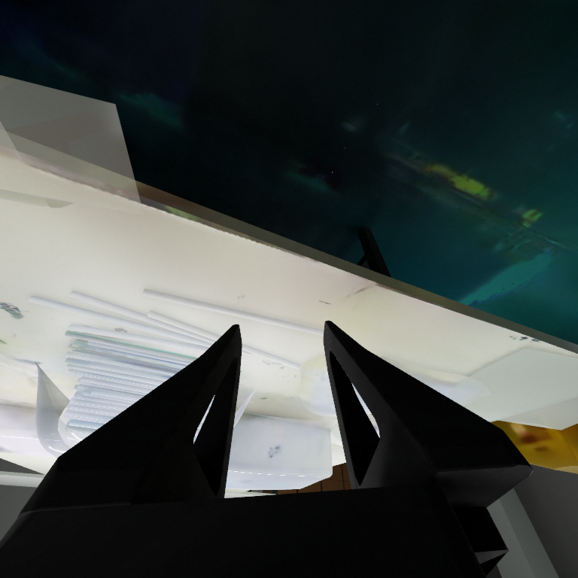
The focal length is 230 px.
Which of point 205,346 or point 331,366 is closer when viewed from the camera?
point 331,366

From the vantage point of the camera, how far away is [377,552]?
32 millimetres

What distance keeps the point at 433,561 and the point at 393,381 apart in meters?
0.035

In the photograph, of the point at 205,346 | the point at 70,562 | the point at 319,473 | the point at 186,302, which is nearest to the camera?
the point at 70,562

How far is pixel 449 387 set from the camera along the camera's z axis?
349mm

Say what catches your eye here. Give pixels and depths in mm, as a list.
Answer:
- long white rod (125,311): 254 mm

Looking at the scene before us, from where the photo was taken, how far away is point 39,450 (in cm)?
55.6

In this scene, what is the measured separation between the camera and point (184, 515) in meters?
0.035

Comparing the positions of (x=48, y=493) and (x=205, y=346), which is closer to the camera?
(x=48, y=493)

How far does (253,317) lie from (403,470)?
0.213 meters

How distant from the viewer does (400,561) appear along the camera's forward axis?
0.102 ft

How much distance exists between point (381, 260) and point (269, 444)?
67.5 centimetres

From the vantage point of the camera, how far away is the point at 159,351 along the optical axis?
0.316 meters

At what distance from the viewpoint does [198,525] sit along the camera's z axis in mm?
34

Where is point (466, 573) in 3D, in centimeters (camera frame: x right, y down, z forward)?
(2.3, 3.7, 3.0)

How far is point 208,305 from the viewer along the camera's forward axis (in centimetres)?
24.3

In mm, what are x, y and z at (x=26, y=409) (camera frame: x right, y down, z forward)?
(-583, 267, 507)

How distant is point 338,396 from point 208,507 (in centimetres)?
7.1
